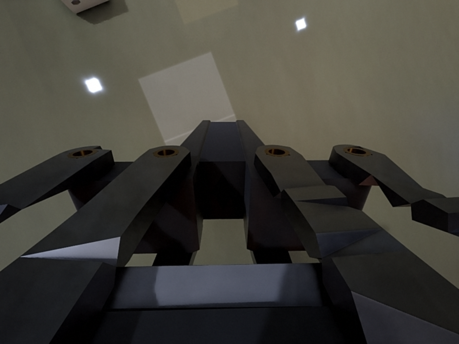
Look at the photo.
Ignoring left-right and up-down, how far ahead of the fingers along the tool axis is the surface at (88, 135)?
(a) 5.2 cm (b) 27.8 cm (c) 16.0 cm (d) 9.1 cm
a
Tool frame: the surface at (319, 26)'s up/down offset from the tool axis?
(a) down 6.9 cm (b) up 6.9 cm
b
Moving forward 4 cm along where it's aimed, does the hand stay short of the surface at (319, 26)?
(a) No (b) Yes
b
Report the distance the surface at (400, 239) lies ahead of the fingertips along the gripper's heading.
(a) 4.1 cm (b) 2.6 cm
b
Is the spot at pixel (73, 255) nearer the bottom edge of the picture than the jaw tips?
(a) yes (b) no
a
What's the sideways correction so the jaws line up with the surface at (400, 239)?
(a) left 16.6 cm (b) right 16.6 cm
b
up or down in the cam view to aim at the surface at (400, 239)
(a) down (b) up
a
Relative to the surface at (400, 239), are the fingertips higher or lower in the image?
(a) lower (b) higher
b
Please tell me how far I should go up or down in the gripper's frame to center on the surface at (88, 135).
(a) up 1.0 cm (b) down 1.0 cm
b
